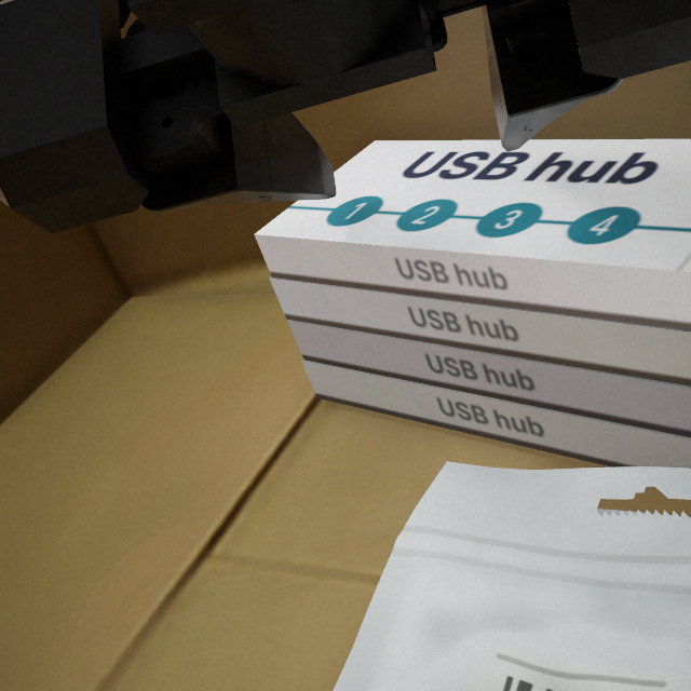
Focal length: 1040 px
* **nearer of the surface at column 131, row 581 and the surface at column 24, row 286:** The surface at column 131, row 581.
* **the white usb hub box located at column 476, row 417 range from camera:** 0.331 m.
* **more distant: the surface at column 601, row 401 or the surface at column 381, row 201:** The surface at column 381, row 201.
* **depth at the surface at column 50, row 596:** 0.346 m.
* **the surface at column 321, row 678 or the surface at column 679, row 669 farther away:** The surface at column 321, row 678.
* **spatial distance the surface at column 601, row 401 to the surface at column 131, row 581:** 0.161 m.
